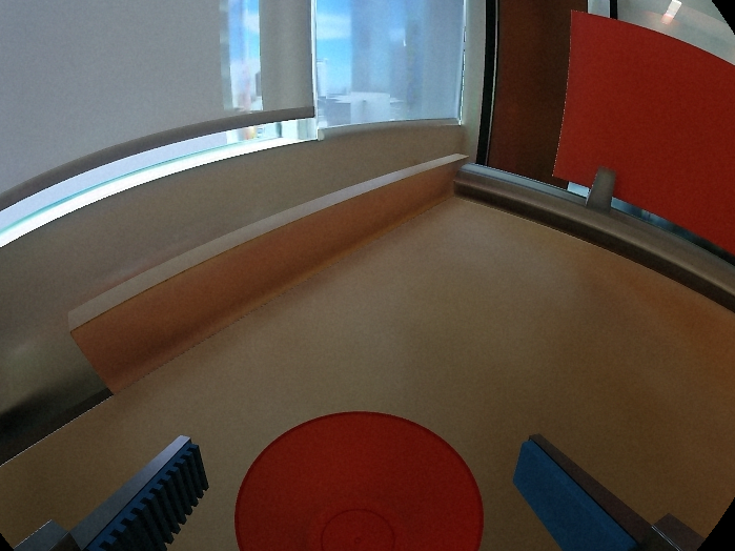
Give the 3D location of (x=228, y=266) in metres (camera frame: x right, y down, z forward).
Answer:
(-0.115, -0.007, 0.236)

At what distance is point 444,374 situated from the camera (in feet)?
0.70

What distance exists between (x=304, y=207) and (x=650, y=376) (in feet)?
1.27

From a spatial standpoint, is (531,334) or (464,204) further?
(464,204)

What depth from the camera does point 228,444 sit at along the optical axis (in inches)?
6.27

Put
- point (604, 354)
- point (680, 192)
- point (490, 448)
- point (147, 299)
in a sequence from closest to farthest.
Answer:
1. point (490, 448)
2. point (147, 299)
3. point (604, 354)
4. point (680, 192)

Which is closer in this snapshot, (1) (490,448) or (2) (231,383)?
(1) (490,448)

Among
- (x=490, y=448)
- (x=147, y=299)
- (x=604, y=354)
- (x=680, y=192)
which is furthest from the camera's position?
(x=680, y=192)

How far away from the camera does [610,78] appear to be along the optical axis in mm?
298

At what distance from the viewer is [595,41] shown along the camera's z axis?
0.920ft

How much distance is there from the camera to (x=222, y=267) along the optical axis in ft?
0.76

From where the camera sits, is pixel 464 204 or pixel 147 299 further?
pixel 464 204

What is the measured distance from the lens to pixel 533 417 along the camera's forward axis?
178 millimetres

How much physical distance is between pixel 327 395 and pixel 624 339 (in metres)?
0.29

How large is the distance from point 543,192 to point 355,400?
1.516 feet

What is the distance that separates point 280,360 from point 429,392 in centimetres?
11.3

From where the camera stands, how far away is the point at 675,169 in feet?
0.94

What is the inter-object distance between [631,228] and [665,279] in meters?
0.10

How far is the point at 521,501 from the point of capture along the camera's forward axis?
5.11 inches

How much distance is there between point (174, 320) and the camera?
0.684 feet

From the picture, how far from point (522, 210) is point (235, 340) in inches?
19.13

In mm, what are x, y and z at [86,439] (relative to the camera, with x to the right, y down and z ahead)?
(-202, 123, 133)

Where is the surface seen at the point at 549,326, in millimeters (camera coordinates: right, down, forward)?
(174, 49, 255)
